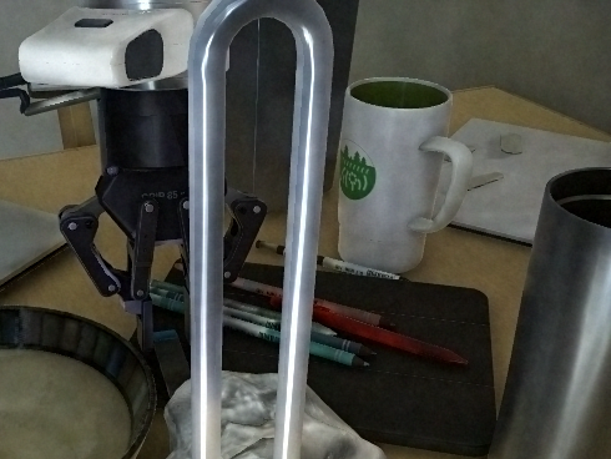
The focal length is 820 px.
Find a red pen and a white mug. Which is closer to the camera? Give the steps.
Red pen: pixel (388, 337), depth ≈ 58.2 cm
White mug: pixel (372, 235), depth ≈ 67.8 cm
Depths: 58.2 < 67.8
Closer: red pen
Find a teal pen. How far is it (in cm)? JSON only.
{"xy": [246, 329], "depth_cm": 59.7}
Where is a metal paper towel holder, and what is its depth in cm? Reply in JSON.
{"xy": [207, 49], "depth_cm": 20.3}
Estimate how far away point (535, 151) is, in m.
0.91
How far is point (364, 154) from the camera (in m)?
0.65
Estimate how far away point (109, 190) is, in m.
0.50
